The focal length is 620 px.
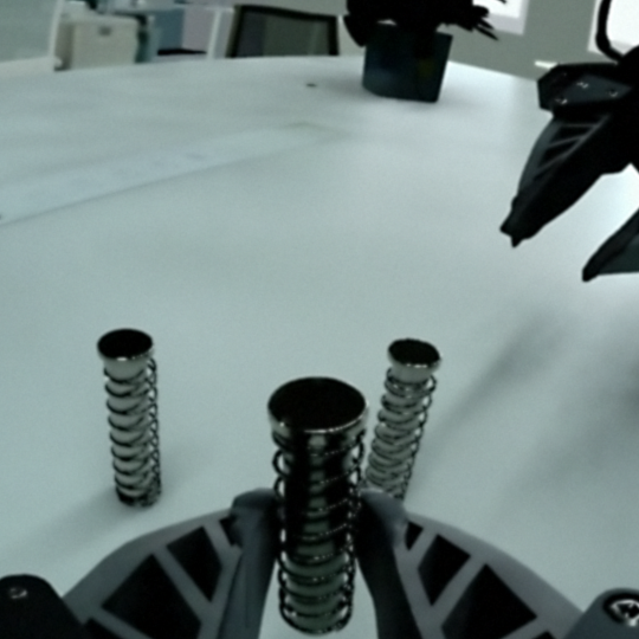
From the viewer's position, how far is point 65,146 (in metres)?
0.537

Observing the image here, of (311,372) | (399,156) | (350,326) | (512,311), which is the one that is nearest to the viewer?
(311,372)

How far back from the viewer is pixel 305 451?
94 mm

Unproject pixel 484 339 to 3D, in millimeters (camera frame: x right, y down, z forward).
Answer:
(86, 11, 314)

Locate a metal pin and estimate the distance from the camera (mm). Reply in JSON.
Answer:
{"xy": [343, 418], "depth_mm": 95}

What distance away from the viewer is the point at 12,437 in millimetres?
206

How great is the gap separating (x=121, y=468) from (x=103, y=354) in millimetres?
43

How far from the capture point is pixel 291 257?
1.229 feet

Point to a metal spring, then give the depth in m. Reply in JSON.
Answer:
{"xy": [282, 595], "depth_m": 0.119}

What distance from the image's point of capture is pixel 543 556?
18.9 cm

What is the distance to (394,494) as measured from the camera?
203mm

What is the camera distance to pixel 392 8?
82.7 cm

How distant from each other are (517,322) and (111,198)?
11.53 inches

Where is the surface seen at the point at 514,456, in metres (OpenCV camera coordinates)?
(0.077, 0.055, 0.234)

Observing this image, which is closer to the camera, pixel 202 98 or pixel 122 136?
pixel 122 136

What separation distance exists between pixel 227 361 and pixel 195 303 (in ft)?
0.176

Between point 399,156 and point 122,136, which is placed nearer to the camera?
point 122,136

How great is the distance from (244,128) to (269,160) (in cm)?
13.1

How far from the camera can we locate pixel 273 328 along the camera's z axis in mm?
299
